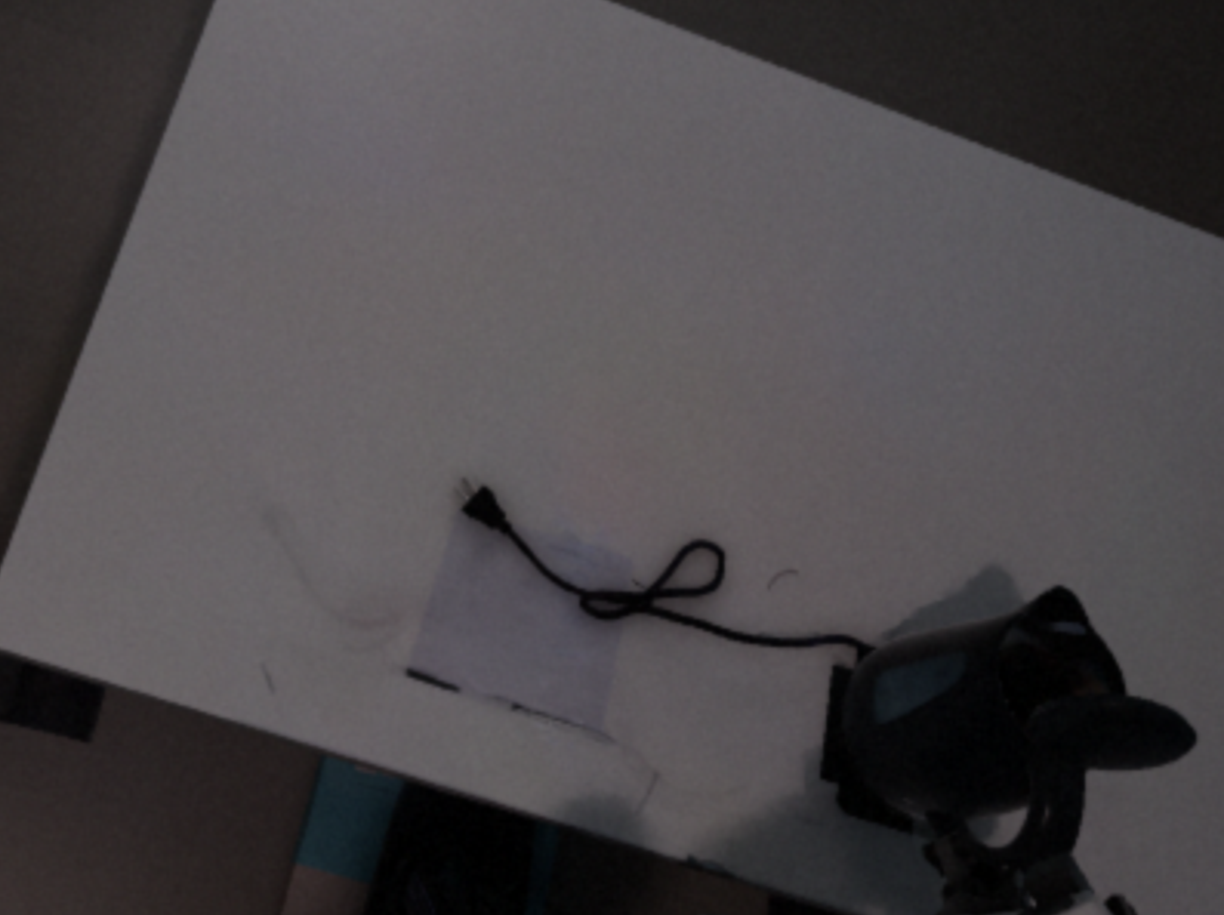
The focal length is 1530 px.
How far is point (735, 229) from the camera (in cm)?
149.7
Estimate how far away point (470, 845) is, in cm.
188.1
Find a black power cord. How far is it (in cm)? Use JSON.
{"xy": [491, 512], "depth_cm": 130.4}
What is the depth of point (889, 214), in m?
1.55
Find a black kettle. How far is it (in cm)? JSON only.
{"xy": [1062, 707], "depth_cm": 108.1}
